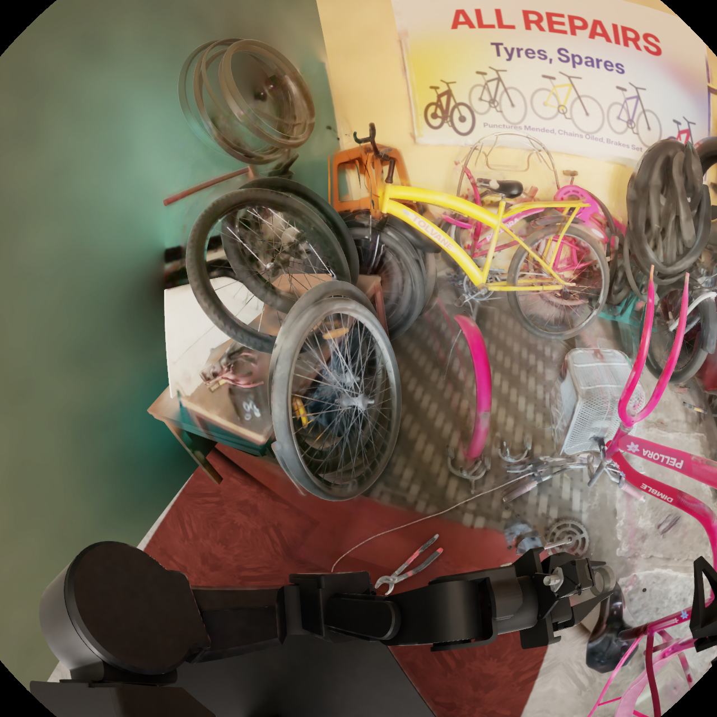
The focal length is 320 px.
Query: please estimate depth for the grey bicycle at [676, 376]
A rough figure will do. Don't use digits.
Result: Eighty-six centimetres
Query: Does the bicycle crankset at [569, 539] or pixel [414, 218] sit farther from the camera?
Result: Pixel [414, 218]
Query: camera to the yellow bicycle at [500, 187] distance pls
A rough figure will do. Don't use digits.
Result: One hundred eight centimetres
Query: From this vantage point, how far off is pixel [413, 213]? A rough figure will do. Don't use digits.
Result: One hundred twenty-three centimetres
